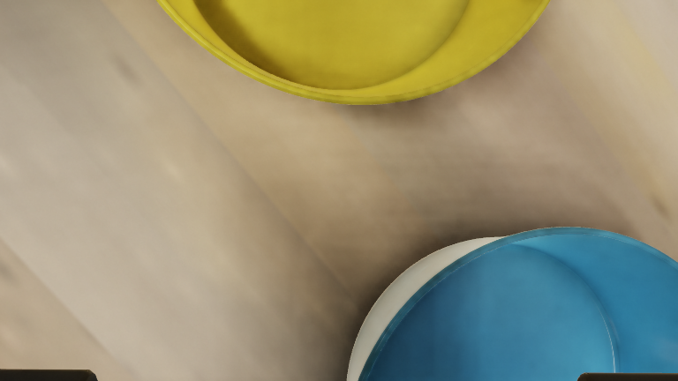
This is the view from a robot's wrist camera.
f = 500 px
### how far away is the spot at pixel (222,23) from the camera in this shot
1: 9.1 centimeters 2: 25.9 centimeters 3: 15.4 centimeters 4: 5.4 centimeters
3

### Camera-to-spot at pixel (545,280) range?
1: 17.3 centimeters 2: 36.6 centimeters
1

### depth from camera for the spot at pixel (543,259)
1: 150.4 centimeters 2: 17.3 centimeters 3: 35.5 centimeters 4: 73.1 centimeters
2

### Is the spot at pixel (383,308) or is the spot at pixel (535,248) the farther one from the camera?
1: the spot at pixel (535,248) 2: the spot at pixel (383,308)
1

